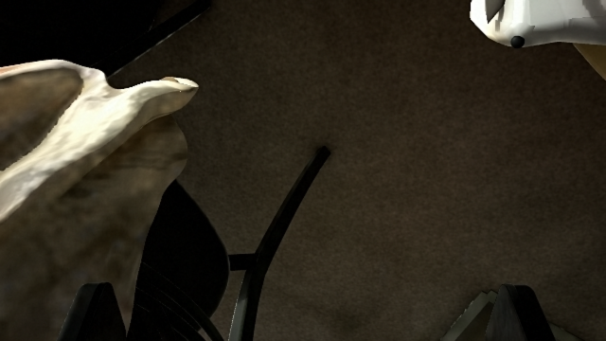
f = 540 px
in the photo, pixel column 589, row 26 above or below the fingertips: above
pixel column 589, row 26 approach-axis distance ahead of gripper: 13.8 centimeters
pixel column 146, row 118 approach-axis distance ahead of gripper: 30.7 centimeters
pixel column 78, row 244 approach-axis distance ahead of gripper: 20.7 centimeters
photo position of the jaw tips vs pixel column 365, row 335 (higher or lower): higher
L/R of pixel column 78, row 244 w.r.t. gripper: left
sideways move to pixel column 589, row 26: right by 12.8 centimeters
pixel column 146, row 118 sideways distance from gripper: left by 13.5 centimeters
